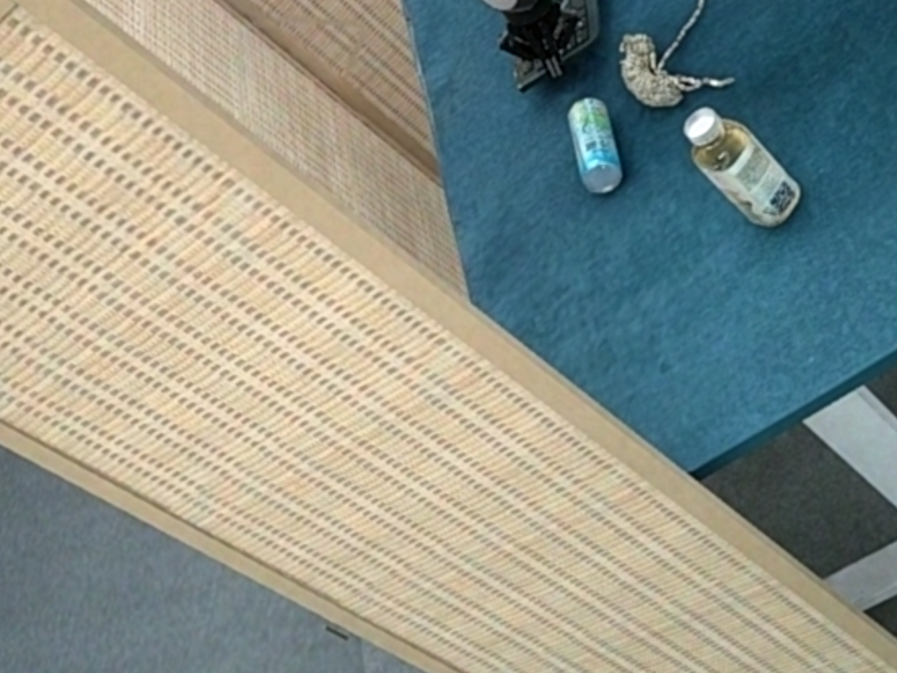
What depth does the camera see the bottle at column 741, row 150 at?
~1.56 metres
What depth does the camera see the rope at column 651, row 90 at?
~1.87 metres
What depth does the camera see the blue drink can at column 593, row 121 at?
~1.90 metres
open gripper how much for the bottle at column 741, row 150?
~0.07 metres
